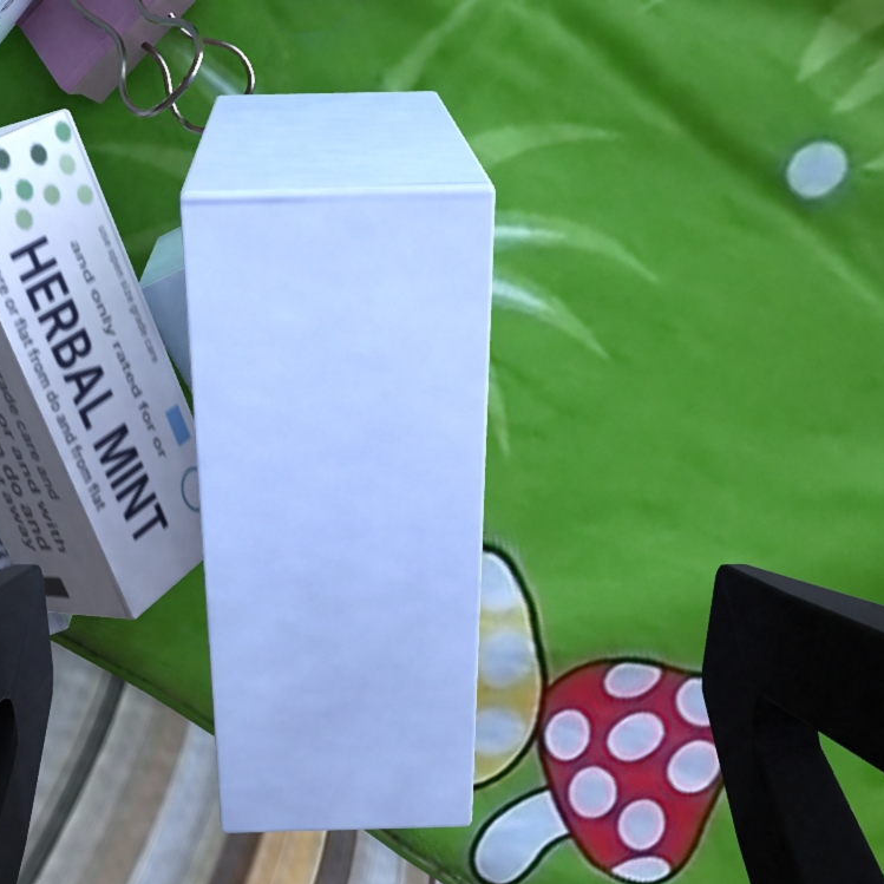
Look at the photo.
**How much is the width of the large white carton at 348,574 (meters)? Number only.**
0.033

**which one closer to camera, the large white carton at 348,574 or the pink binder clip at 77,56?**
large white carton

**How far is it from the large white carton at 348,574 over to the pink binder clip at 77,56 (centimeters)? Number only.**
10.6

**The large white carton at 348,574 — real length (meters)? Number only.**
0.098

